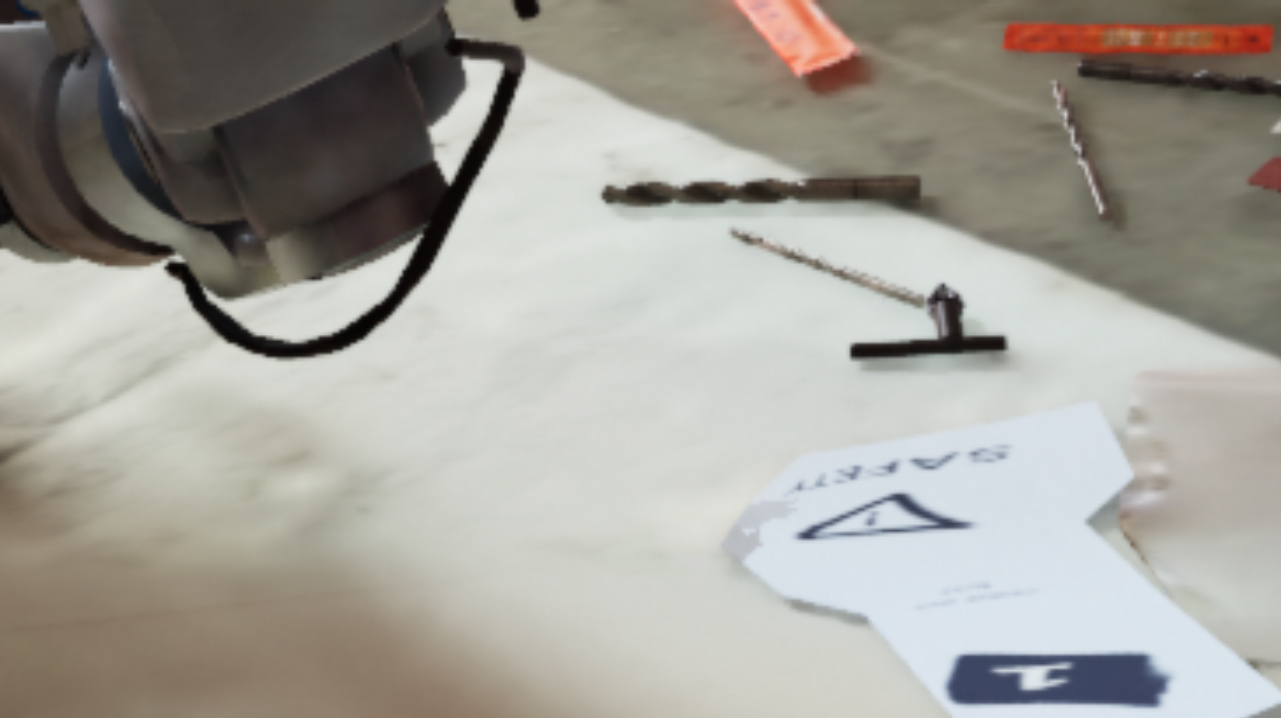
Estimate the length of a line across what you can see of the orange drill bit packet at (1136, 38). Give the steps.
Actual size ≈ 10.5 cm
Endpoints: (1005, 38), (1270, 38)
Size in pixels = 1270 − 1005 = 265 px
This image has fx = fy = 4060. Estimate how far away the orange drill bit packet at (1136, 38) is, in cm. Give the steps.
Depth = focal length × actual size ÷ size in pixels = 4060 × 10.5 ÷ 265 = 160.9 cm
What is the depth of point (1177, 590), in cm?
129.4
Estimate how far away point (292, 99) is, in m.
1.164
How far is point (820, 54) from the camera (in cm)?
160.4
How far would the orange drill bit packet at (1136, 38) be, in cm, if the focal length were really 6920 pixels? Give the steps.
Depth = focal length × actual size ÷ size in pixels = 6920 × 10.5 ÷ 265 = 274.2 cm
